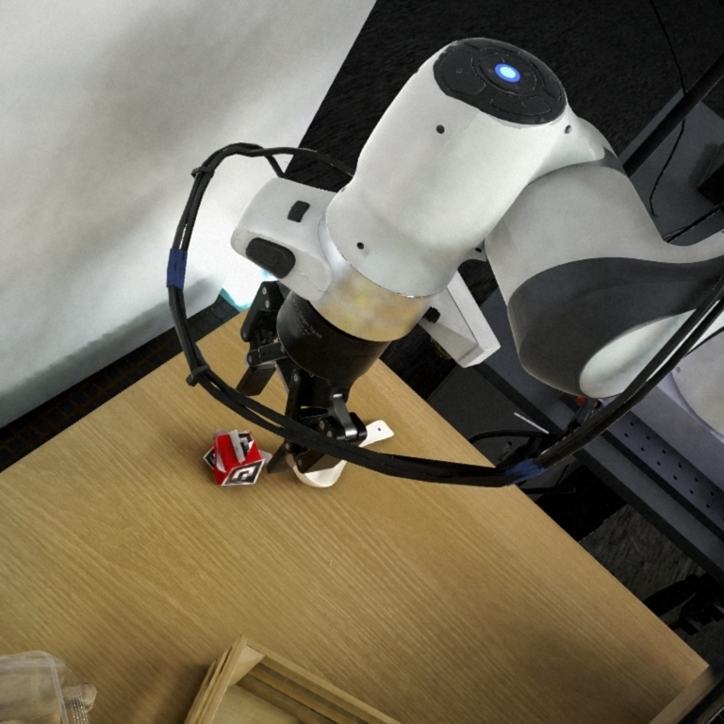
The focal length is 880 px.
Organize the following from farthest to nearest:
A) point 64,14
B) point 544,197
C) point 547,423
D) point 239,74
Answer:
point 547,423
point 239,74
point 544,197
point 64,14

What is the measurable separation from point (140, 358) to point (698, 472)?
67.8 centimetres

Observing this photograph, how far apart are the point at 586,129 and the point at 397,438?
396 mm

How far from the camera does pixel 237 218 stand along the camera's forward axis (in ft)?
2.787

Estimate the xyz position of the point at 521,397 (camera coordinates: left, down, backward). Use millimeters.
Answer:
(-188, 42, -1036)

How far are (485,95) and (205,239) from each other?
44.4 cm

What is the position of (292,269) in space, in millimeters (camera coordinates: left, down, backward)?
(42, -56, -534)

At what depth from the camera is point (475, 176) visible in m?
0.451

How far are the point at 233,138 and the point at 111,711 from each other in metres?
0.433

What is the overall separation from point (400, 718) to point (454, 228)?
387 millimetres

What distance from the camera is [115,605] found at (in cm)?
61.1

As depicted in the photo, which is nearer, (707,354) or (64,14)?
(64,14)

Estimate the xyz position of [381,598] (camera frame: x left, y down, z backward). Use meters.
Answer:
(-0.016, 0.192, -0.715)

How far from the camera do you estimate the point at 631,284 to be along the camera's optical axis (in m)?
0.451

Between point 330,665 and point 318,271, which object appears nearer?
point 318,271

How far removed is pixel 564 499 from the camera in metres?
1.289

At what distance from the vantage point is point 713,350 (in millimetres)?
1043

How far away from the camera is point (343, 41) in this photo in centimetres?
73.4

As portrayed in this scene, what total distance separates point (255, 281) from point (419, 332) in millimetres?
1107

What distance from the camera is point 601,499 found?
1258 mm

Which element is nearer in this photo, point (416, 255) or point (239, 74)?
point (416, 255)

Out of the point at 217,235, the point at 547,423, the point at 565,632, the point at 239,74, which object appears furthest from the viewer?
the point at 547,423

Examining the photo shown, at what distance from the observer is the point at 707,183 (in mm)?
1593
